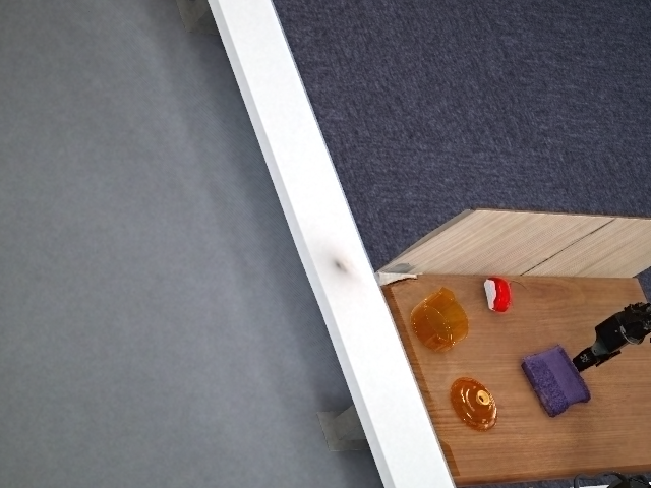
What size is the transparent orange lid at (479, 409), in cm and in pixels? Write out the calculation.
Actual size ~ 8.9 cm
Edge pixels: (453, 383), (495, 425)
Size in pixels = sqrt((495 - 453)**2 + (425 - 383)**2) = 59 px
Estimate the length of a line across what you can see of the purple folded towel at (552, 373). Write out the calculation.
Actual size ~ 9.5 cm
Edge pixels: (541, 352), (570, 406)
Size in pixels = sqrt((570 - 541)**2 + (406 - 352)**2) = 61 px
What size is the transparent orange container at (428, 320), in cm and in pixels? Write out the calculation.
Actual size ~ 8.2 cm
Edge pixels: (424, 298), (454, 344)
Size in pixels = sqrt((454 - 424)**2 + (344 - 298)**2) = 55 px
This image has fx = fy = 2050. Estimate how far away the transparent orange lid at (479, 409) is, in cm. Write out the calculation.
Distance = focal length * actual size / size in pixels = 2050 * 8.9 / 59 = 309.2 cm
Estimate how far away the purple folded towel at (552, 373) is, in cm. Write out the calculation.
Distance = focal length * actual size / size in pixels = 2050 * 9.5 / 61 = 319.3 cm
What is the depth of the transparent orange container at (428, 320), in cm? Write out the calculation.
Distance = focal length * actual size / size in pixels = 2050 * 8.2 / 55 = 305.6 cm
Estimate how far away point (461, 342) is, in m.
3.108
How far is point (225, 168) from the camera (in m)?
3.000
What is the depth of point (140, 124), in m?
2.942
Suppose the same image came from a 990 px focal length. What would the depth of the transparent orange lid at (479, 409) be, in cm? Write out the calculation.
Distance = focal length * actual size / size in pixels = 990 * 8.9 / 59 = 149.3 cm
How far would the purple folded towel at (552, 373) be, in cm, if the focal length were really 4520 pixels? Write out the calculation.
Distance = focal length * actual size / size in pixels = 4520 * 9.5 / 61 = 703.9 cm
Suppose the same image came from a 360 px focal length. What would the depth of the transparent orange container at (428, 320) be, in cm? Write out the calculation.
Distance = focal length * actual size / size in pixels = 360 * 8.2 / 55 = 53.7 cm
